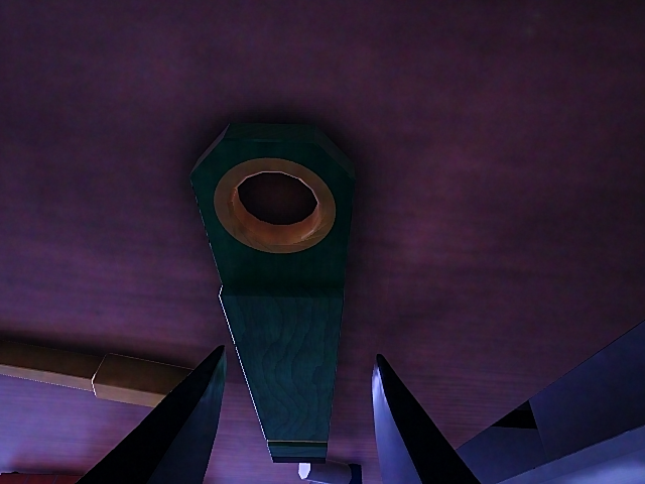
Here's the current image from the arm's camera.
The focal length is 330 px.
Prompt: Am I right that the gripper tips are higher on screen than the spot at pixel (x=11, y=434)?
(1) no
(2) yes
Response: 2

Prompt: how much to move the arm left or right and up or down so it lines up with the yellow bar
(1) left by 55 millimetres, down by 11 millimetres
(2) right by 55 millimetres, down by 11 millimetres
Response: 1

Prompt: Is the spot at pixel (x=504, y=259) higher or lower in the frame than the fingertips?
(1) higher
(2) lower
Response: 1

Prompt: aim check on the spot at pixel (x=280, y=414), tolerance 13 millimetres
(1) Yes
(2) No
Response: 2

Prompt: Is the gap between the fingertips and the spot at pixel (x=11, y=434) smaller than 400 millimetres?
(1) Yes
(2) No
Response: 1

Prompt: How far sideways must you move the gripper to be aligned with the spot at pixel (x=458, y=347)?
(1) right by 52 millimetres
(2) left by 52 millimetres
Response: 1

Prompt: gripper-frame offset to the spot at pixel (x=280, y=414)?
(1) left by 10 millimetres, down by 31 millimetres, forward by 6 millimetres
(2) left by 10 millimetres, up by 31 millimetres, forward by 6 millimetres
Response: 1

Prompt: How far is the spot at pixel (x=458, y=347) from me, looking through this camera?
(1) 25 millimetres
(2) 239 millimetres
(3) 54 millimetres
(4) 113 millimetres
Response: 4

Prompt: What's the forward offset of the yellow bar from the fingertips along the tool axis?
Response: 7 millimetres

